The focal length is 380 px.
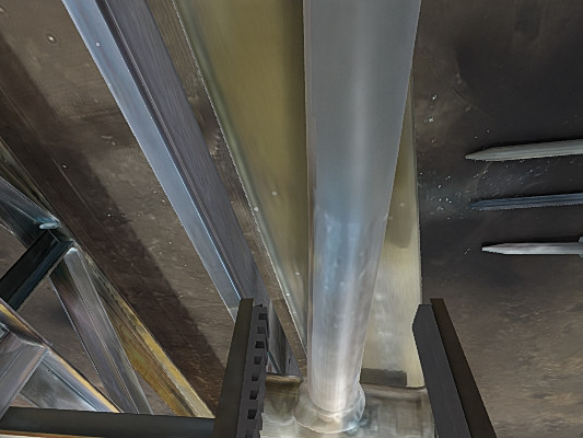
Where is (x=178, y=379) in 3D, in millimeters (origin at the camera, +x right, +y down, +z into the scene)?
(-263, 376, 891)

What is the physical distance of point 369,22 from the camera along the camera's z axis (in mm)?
61

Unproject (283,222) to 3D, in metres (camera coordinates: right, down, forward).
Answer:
(-0.002, 0.001, 0.122)

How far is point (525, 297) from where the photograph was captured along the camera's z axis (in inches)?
26.73

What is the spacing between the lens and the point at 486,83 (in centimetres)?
44.7

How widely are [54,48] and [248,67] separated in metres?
0.534

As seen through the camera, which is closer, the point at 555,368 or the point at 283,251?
the point at 283,251

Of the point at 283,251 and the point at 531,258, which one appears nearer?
the point at 283,251

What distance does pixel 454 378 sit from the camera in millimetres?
83

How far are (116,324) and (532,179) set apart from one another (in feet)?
2.520

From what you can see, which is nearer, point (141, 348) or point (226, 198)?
point (226, 198)

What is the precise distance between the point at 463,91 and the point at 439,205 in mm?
180

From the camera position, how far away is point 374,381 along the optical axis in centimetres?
17.6

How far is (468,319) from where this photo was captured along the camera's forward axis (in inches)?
29.20

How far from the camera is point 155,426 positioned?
1.112 feet

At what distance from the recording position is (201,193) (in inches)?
8.73

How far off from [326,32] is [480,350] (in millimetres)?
906
